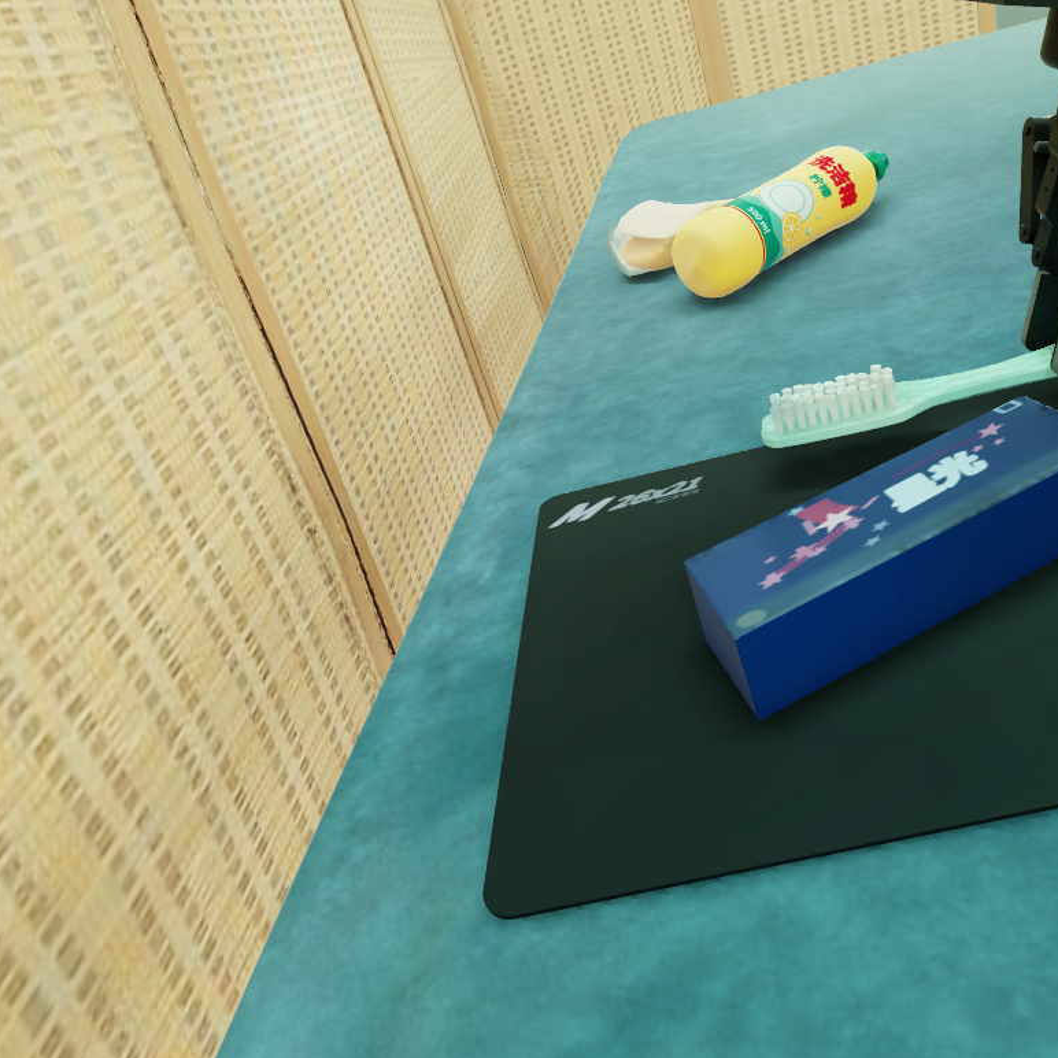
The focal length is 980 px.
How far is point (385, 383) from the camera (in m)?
0.802
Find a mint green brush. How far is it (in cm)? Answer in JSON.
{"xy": [843, 420], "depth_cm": 45.2}
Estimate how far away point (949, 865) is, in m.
0.273
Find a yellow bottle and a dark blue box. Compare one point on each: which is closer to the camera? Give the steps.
Yellow bottle: pixel (769, 213), depth ≈ 70.5 cm
Dark blue box: pixel (984, 513), depth ≈ 35.0 cm
Comparison: 35.0 < 70.5
Closer to the camera: dark blue box
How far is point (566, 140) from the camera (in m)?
1.511
